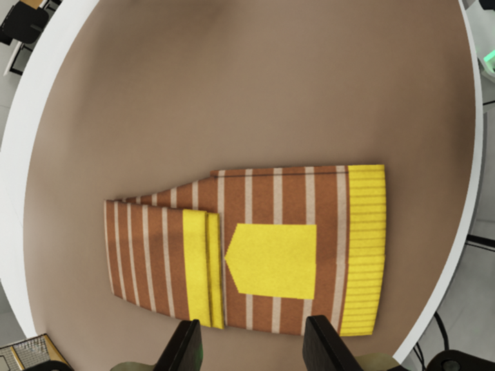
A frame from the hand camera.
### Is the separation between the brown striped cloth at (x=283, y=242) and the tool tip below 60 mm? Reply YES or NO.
NO

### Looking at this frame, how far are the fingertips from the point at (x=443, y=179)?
203 mm

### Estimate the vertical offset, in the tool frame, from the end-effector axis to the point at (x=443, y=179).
72 mm up

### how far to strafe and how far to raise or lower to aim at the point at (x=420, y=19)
206 mm to the right, then 266 mm up

